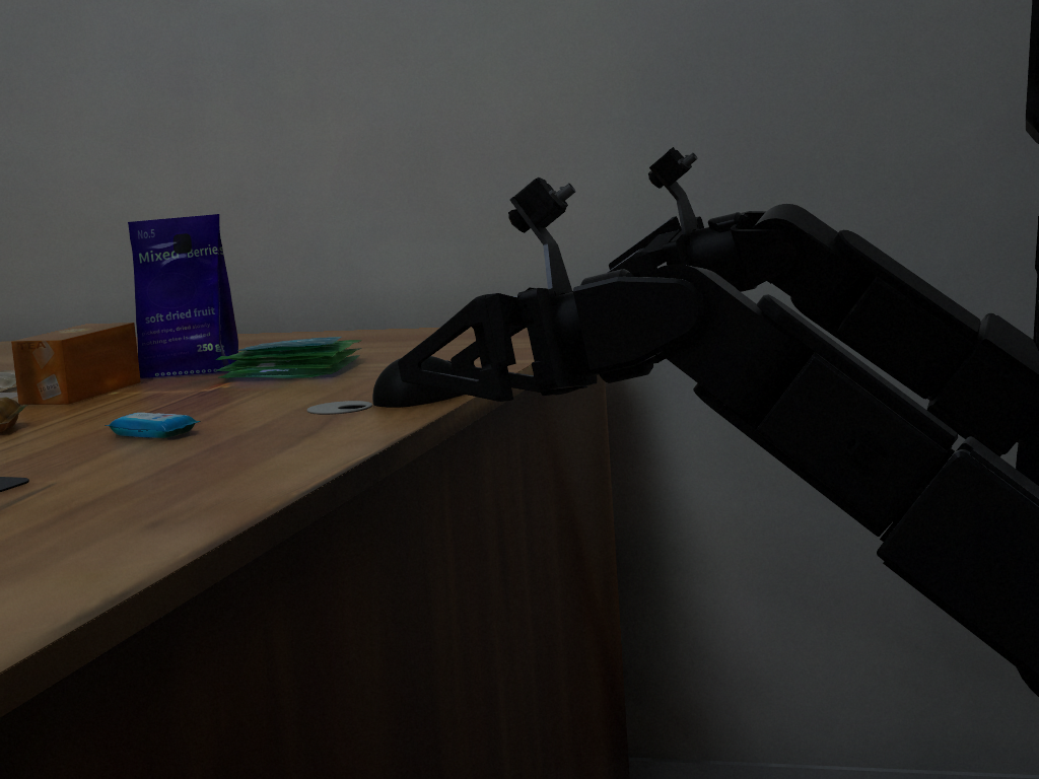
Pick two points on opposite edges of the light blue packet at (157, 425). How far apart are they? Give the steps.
Physical span ≈ 9.3 cm
Edges: (104, 425), (193, 425)
Apparent span = 193 − 104 = 89 px
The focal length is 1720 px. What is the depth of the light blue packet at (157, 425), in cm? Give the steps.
Distance = focal length × physical span / apparent span = 1720 × 9.3 / 89 = 179.7 cm
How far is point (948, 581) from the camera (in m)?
1.007
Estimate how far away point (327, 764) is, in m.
1.433
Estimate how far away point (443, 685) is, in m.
1.718
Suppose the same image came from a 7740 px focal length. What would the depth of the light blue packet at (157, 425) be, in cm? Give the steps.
Distance = focal length × physical span / apparent span = 7740 × 9.3 / 89 = 808.8 cm
